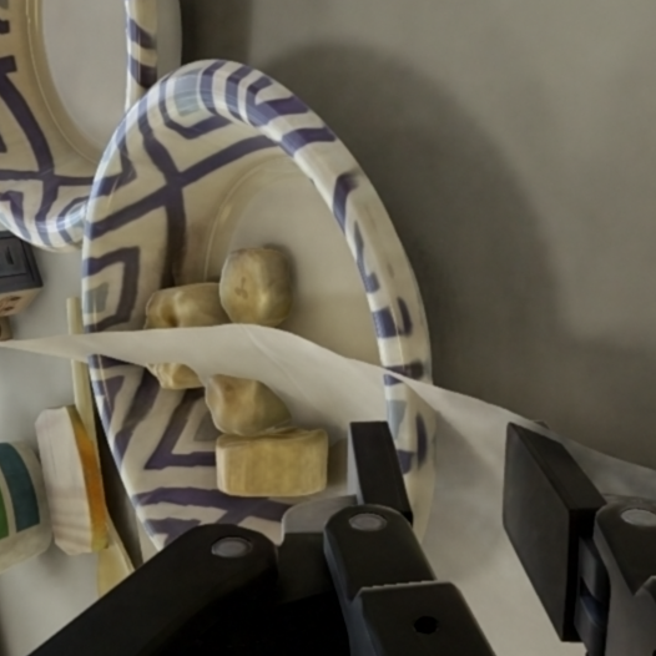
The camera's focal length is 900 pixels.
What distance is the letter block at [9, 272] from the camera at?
39.6 centimetres

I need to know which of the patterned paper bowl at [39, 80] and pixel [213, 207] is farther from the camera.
the patterned paper bowl at [39, 80]

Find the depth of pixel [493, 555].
22.3 centimetres

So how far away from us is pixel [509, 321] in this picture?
21.2 centimetres

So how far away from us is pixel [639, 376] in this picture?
18.9 centimetres

